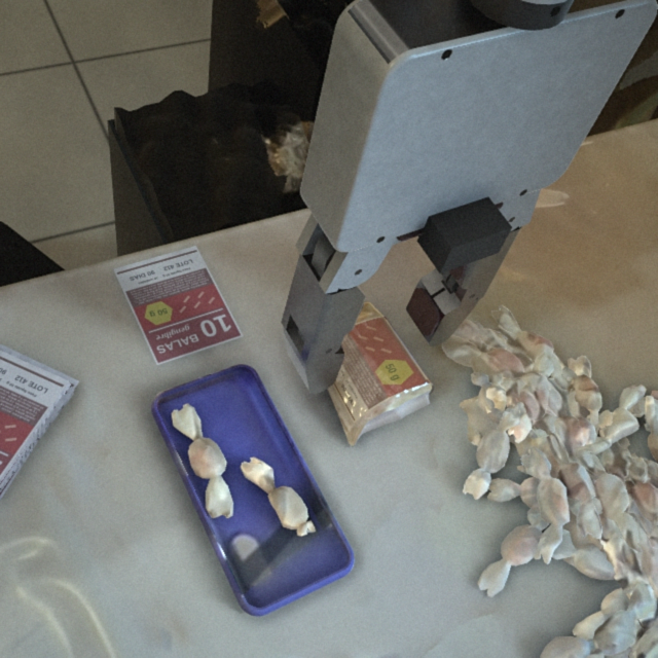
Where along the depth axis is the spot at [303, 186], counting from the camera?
43.1 centimeters
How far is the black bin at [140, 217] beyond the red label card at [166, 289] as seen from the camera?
65.1 centimeters
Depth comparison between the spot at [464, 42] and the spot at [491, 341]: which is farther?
the spot at [491, 341]
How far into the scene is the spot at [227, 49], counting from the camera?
157.1 centimeters
